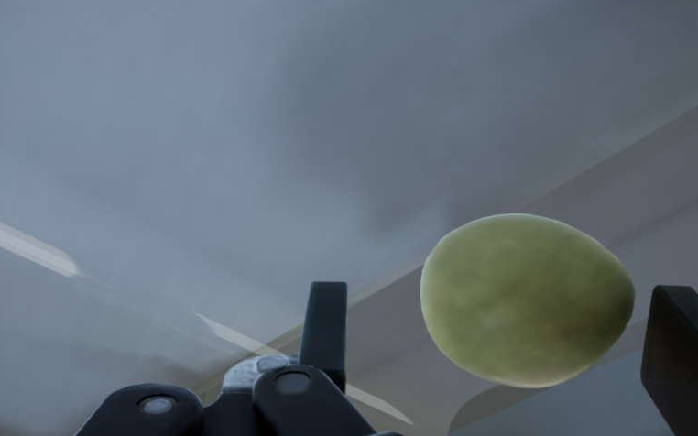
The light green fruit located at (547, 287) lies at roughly 15.5 cm from the camera.
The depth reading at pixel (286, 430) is 11.0 cm.
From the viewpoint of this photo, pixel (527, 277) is 15.4 cm away.
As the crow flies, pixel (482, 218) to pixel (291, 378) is 6.2 cm.
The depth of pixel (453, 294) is 15.9 cm.
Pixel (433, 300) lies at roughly 16.4 cm from the camera.
